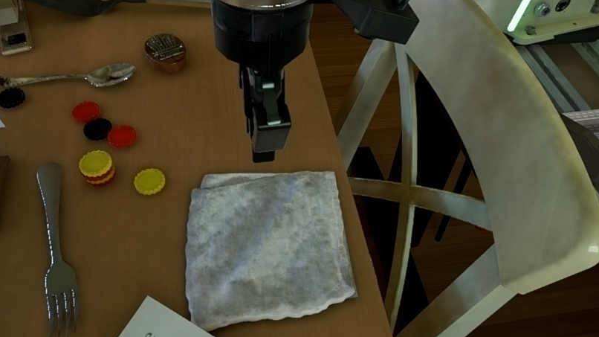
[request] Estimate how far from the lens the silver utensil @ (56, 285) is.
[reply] 17.4 inches
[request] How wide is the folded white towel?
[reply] 6.3 inches
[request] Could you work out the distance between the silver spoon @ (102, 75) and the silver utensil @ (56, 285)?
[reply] 11.6 inches
